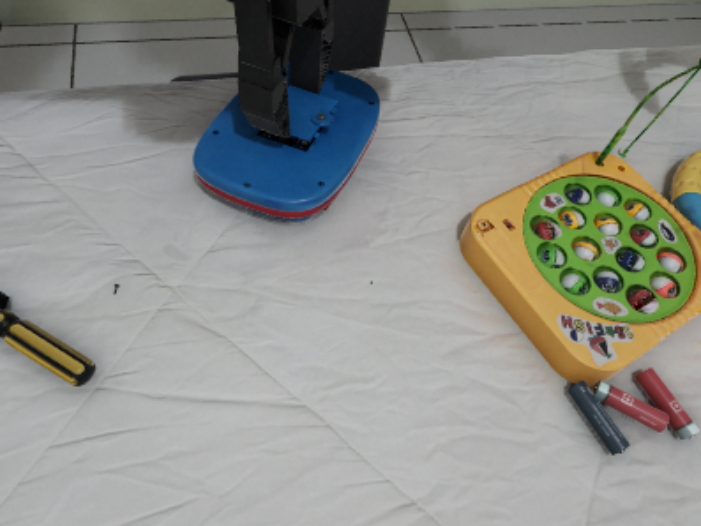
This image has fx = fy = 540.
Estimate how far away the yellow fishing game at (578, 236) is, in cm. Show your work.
Physical size ≈ 15.7 cm
Opposite edges: (532, 178), (661, 340)
Size in pixels = √((661 - 532)² + (340 - 178)²) = 207 px
Distance = focal length × physical size / size in pixels = 540 × 15.7 / 207 = 41.0 cm
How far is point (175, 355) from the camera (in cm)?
36.9
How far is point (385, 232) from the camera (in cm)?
44.4
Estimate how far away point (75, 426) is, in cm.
33.7
